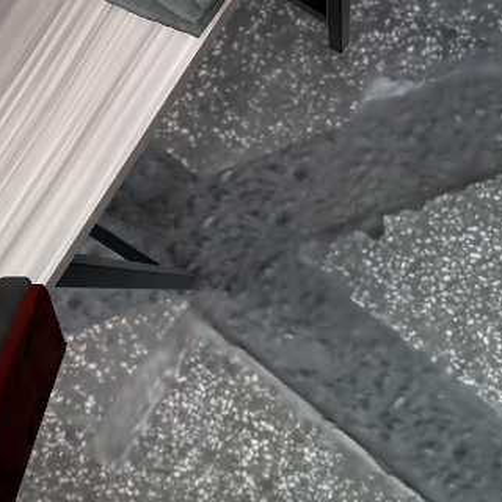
1. How far forward of the tool tip is the surface at (21,5), along the tool axis? Measure in cm.
31.2 centimetres
2. What's the horizontal offset of the surface at (21,5) from the tool tip in this view? Measure in cm.
16.9 centimetres left
